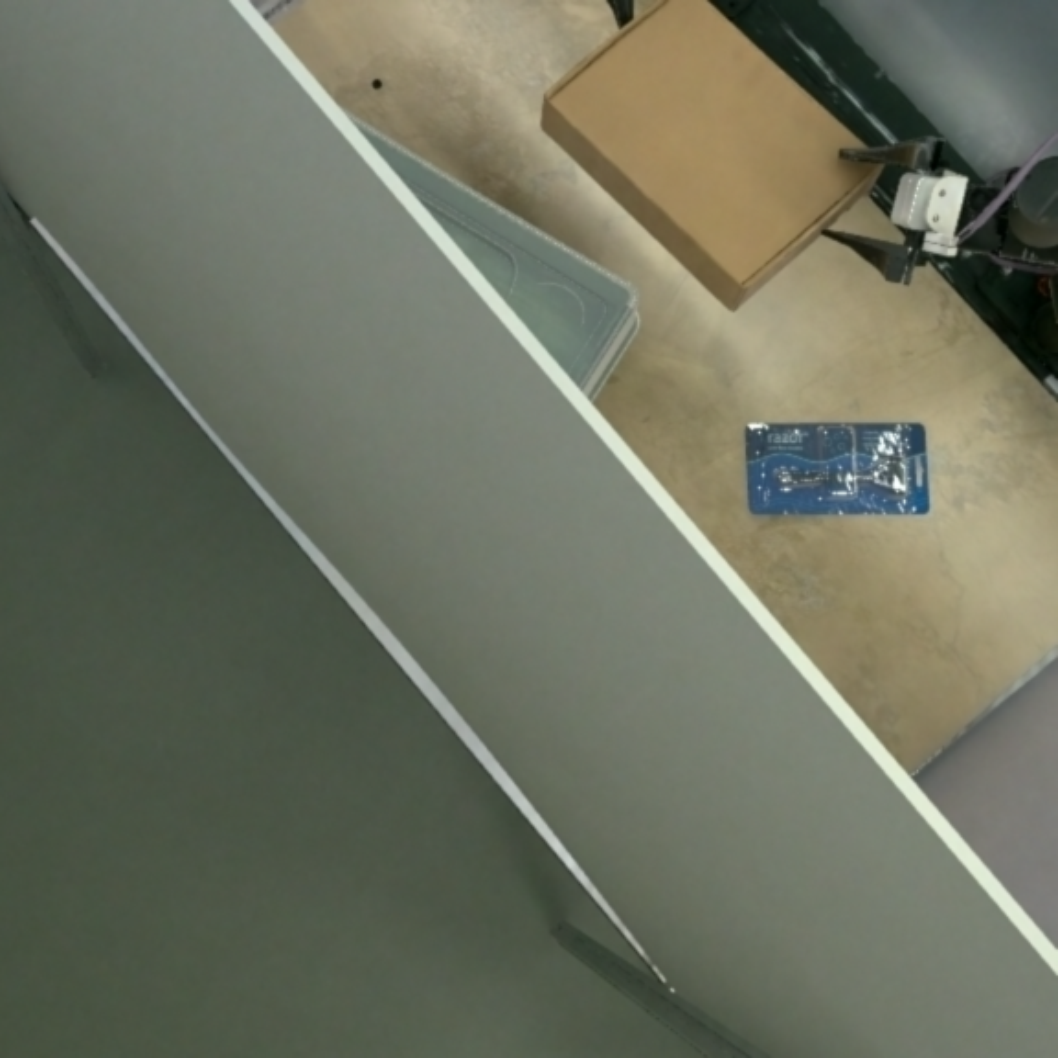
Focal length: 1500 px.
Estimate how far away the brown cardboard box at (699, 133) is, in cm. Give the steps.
Real size ≈ 27.5 cm
Edge pixels: (605, 42), (811, 242)
Size in the image = √((811 - 605)² + (242 - 42)²) = 287 px
Depth = focal length · real size / size in the image = 1500 · 27.5 / 287 = 143.7 cm
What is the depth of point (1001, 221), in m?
1.285
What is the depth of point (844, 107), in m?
1.723
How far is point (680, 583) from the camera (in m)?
0.515
